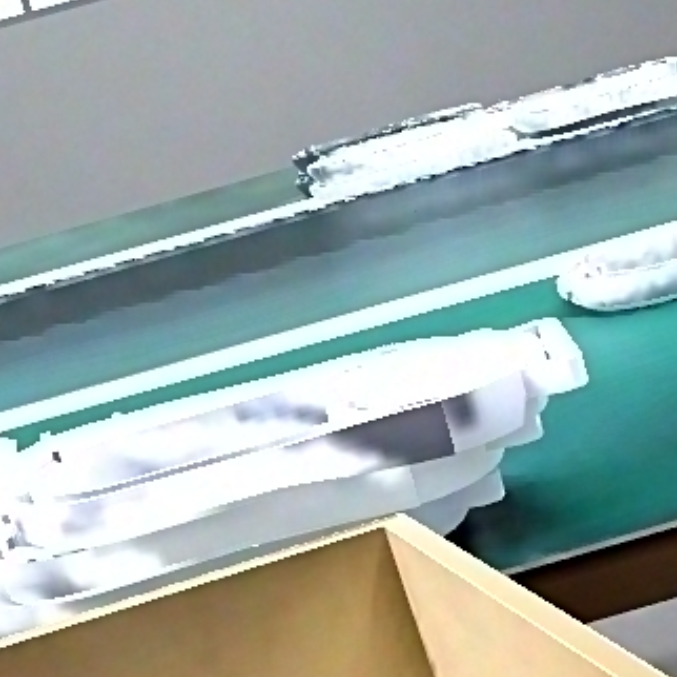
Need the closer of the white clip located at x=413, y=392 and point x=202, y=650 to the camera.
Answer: Point x=202, y=650
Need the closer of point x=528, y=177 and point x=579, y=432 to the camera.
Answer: Point x=579, y=432
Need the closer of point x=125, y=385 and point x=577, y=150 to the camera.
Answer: Point x=125, y=385
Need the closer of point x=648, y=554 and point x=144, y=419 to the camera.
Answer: Point x=648, y=554
